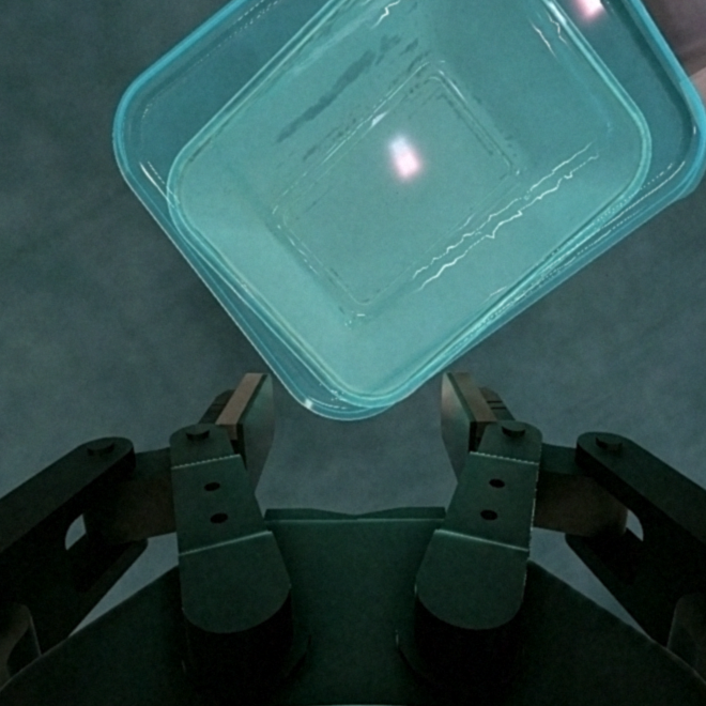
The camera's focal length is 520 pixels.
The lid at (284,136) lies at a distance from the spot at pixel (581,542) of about 5 inches.
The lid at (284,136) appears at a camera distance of 6 inches.
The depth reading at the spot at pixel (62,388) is 10 inches.
